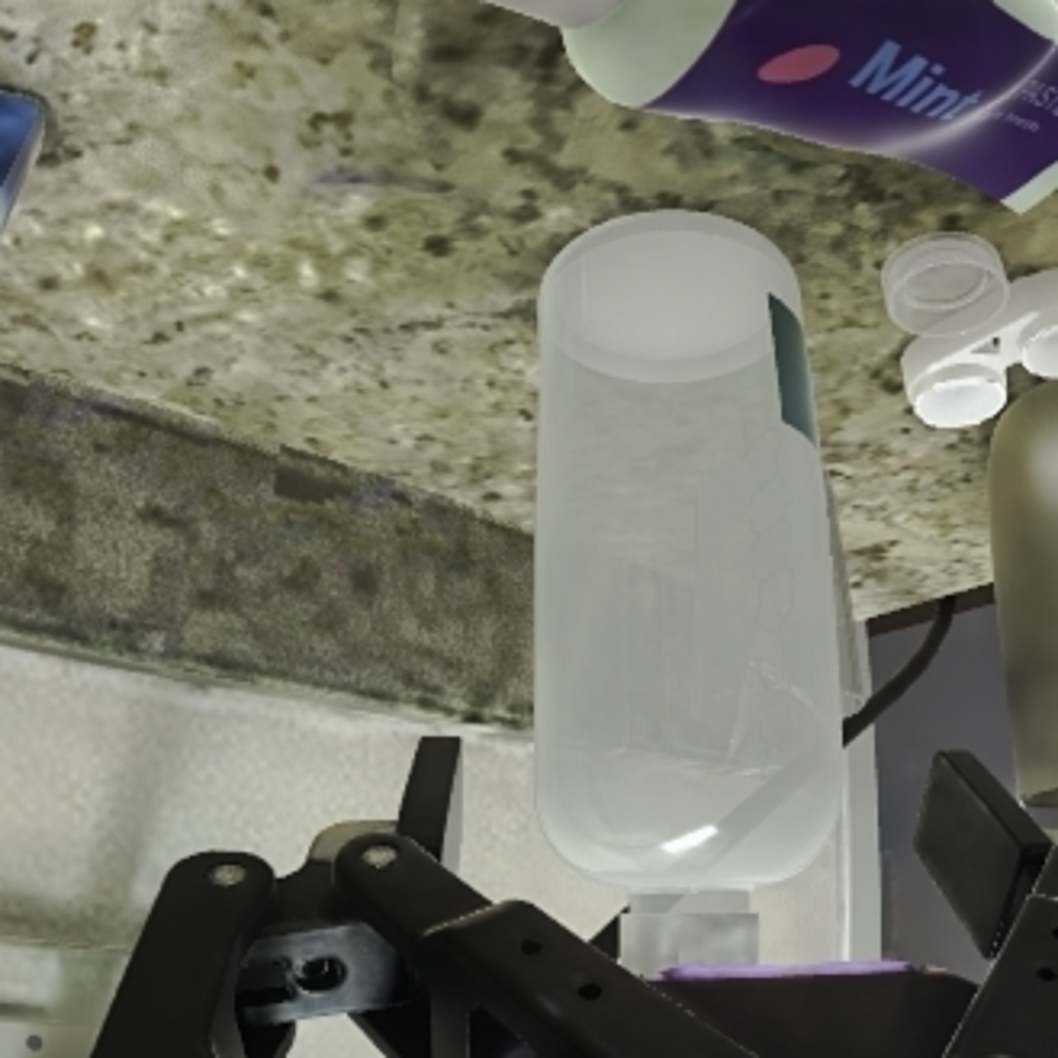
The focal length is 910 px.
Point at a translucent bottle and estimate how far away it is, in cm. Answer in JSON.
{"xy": [670, 638], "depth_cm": 14.6}
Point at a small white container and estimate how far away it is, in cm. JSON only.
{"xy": [1040, 326], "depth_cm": 17.5}
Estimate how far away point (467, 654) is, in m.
0.30
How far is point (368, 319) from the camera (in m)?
0.21
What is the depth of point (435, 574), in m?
0.29
